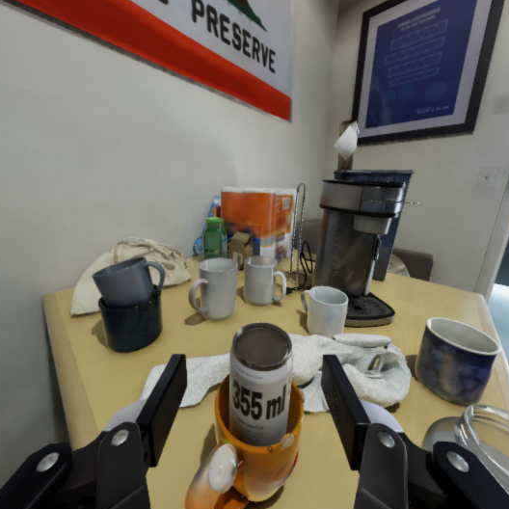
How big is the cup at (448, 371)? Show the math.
Real size ≈ 11.9 cm
Endpoints: (439, 397), (467, 325)
Size in pixels = √((467 - 439)² + (397 - 325)²) = 77 px
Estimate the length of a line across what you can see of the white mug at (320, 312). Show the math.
Real size ≈ 7.8 cm
Endpoints: (306, 312), (347, 312)
Size in pixels = 347 - 306 = 41 px
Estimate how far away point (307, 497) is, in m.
0.202
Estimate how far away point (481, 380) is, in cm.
27.8
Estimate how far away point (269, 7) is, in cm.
95.7
